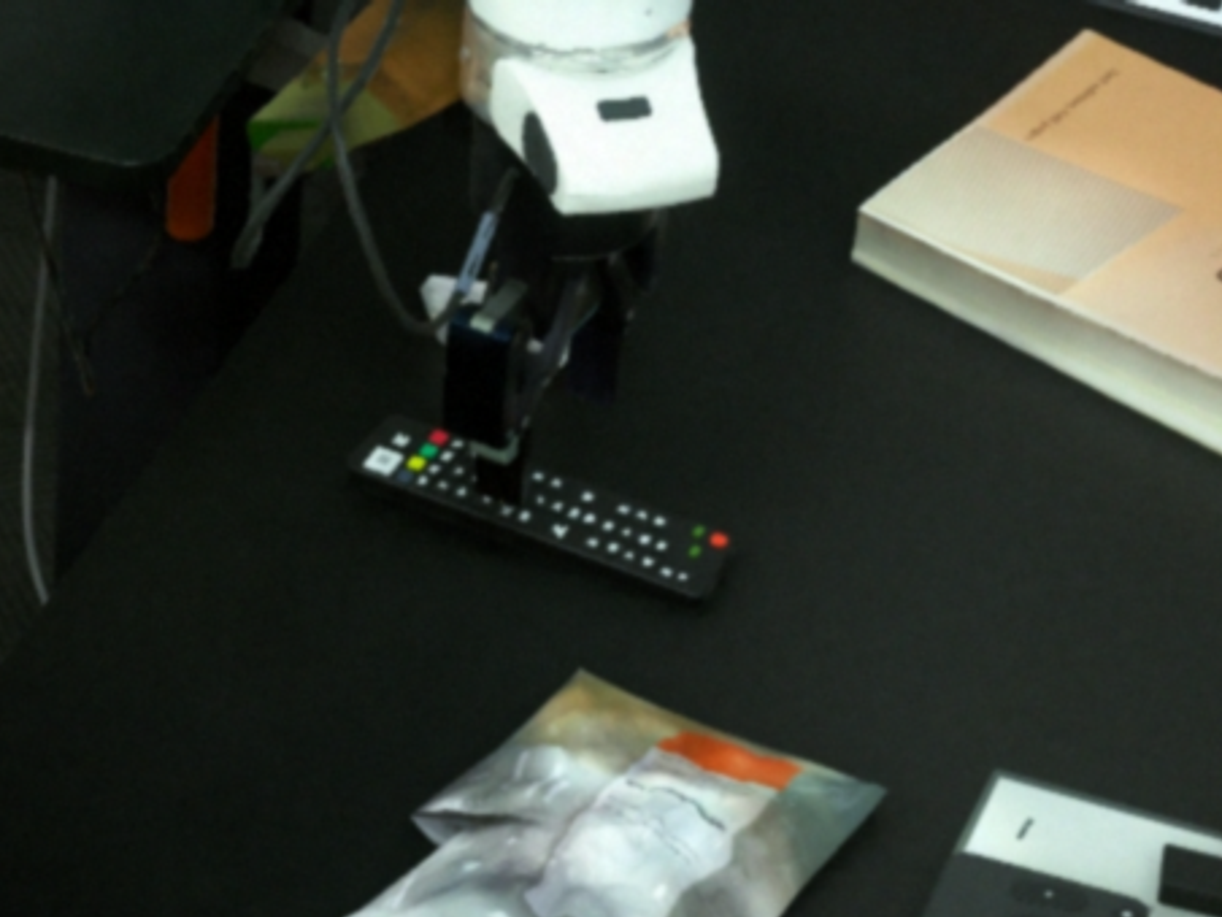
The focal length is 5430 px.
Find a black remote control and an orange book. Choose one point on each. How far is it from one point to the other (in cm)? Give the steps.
Black remote control: pixel (439, 458), depth: about 225.4 cm
Orange book: pixel (1112, 179), depth: about 241.3 cm
Gap in the image plane: about 31.6 cm
Depth gap = 241.3 - 225.4 = 15.9 cm
Total distance = sqrt(gap in the image plane^2 + depth gap^2) = sqrt(31.6^2 + 15.9^2) = 35.4 cm
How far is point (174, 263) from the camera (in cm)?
265.9
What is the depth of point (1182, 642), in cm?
222.6
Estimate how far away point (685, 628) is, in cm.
220.7
